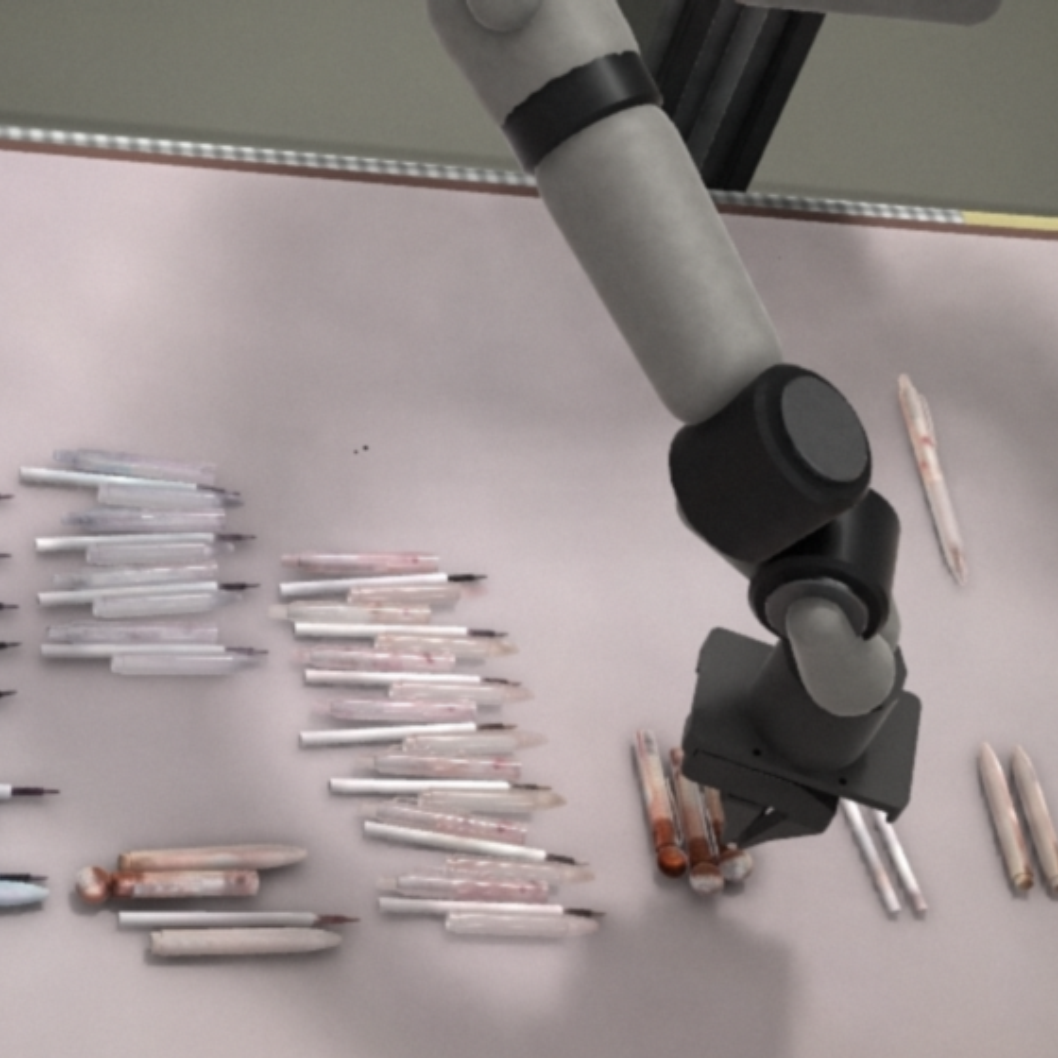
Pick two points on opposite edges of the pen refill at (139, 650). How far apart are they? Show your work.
Real size ≈ 11.0 cm
Edges: (39, 650), (268, 650)
Size in pixels = 268 − 39 = 229 px
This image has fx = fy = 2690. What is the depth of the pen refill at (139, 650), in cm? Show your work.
Distance = focal length × real size / size in pixels = 2690 × 11.0 / 229 = 129.2 cm
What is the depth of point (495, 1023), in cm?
121.3
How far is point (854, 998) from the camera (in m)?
1.27
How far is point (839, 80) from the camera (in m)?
2.50
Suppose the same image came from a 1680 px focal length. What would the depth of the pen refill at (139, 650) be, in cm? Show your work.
Distance = focal length × real size / size in pixels = 1680 × 11.0 / 229 = 80.7 cm
